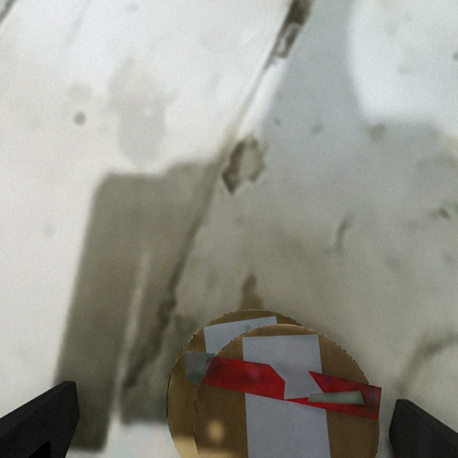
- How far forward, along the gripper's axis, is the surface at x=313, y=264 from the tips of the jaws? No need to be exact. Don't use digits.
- three centimetres
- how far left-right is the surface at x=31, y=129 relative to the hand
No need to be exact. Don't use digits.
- left eight centimetres
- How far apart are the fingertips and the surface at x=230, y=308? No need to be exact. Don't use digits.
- three centimetres
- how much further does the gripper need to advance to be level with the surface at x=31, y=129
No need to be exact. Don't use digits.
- five centimetres
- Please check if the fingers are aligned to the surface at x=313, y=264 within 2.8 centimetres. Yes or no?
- no
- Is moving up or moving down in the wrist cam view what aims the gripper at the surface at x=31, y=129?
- up
